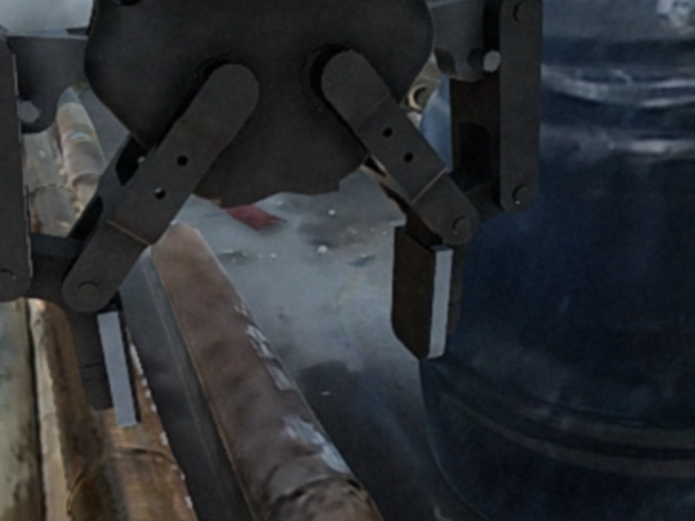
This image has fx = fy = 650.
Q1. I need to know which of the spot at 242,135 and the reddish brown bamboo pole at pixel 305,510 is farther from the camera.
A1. reddish brown bamboo pole at pixel 305,510

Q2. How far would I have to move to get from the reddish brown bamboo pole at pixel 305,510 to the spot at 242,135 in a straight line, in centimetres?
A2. 30.0

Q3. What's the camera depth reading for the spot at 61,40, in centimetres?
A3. 13.3

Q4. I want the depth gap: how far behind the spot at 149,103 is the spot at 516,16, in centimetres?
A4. 2.7

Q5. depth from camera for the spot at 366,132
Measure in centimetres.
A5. 15.7

